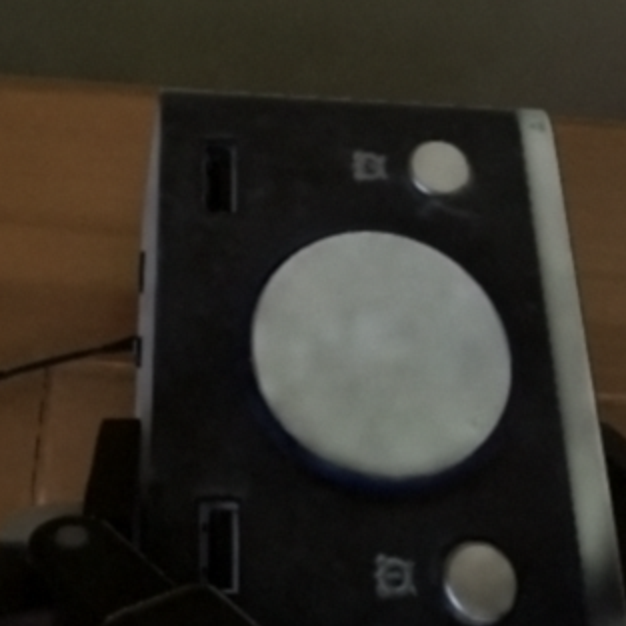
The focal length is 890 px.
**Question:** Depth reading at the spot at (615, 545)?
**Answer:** I'd say 14.0 cm.

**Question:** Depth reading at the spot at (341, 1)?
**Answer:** I'd say 58.2 cm.

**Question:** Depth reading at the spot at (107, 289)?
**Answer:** I'd say 21.7 cm.

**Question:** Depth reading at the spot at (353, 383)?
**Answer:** I'd say 13.5 cm.

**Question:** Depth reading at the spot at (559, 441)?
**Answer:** I'd say 14.3 cm.

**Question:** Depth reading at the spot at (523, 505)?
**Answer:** I'd say 13.9 cm.

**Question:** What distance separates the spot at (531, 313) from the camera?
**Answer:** Around 14.9 cm.

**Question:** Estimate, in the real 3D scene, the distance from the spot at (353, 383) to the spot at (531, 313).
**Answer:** About 3.3 cm, straight-line.

